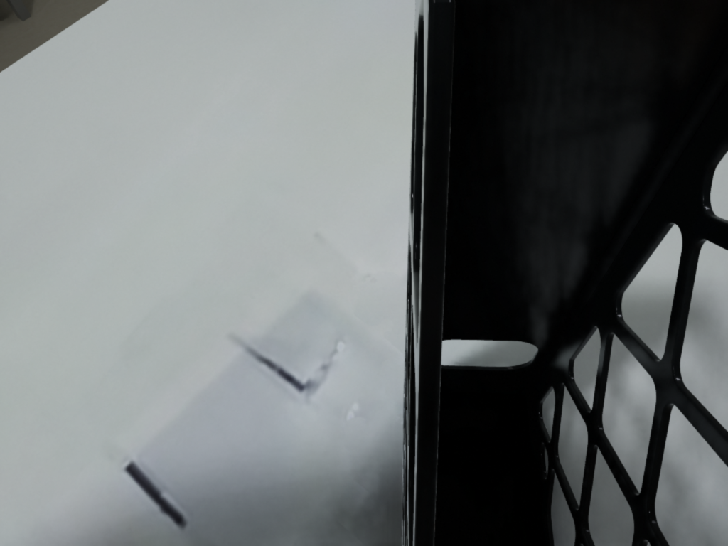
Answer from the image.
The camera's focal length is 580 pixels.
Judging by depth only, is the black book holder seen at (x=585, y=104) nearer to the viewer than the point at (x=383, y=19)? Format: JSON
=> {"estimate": true}
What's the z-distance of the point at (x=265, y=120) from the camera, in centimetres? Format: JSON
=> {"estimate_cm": 45.5}
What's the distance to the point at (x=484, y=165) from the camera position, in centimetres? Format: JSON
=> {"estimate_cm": 16.2}
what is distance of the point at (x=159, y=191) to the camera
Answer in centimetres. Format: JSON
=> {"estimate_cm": 42.5}
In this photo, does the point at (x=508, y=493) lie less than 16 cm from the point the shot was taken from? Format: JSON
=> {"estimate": false}
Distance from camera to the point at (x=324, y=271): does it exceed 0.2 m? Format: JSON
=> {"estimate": true}
